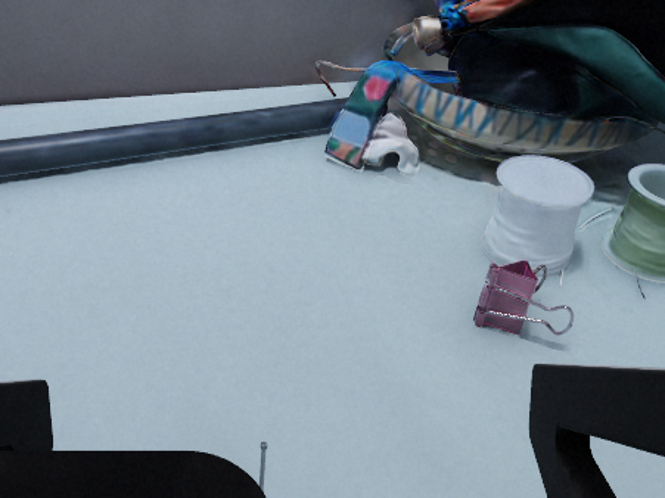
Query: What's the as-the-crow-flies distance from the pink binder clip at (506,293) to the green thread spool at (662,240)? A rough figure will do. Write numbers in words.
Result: Four inches.
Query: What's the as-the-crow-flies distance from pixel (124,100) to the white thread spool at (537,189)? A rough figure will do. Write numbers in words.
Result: Twelve inches.
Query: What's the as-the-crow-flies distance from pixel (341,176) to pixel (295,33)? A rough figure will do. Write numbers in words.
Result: Six inches.
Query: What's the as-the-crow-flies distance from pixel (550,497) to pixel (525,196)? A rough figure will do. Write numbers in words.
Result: Nine inches.
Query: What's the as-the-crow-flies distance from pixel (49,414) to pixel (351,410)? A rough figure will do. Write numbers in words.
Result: Six inches.
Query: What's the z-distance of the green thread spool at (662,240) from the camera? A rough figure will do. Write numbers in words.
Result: Fourteen inches.
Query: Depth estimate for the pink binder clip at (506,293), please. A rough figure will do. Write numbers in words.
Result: Twelve inches.
